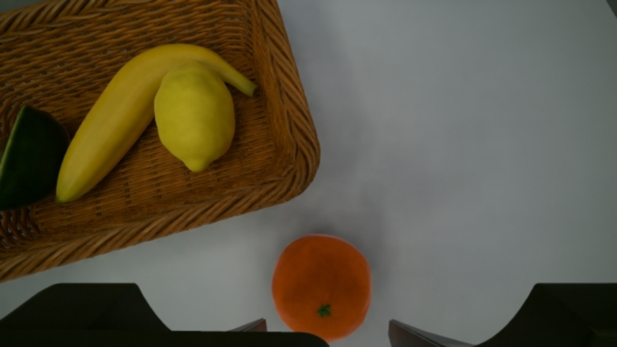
### In terms of depth, which comes first from the camera: the yellow banana at 116,108 or the orange tangerine at 322,304?
orange tangerine

### how far away is the yellow lemon at 189,109 from the camera in this shot
Use mm.
170

### Checking: how far is the surface at 323,330 from my camera right now? Use mm.
156

